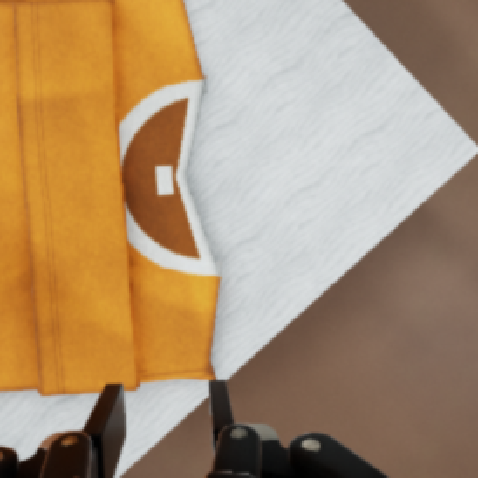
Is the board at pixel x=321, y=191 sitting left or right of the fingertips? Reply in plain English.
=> Right.
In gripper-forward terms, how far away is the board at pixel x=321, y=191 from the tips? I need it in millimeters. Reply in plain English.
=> 146 mm more.
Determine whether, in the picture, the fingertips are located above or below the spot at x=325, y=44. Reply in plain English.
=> The fingertips appear below the spot at x=325, y=44 in the picture.
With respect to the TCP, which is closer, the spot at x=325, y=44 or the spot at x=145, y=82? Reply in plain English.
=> The nearer one: the spot at x=145, y=82.
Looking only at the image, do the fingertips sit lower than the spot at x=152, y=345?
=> Yes.
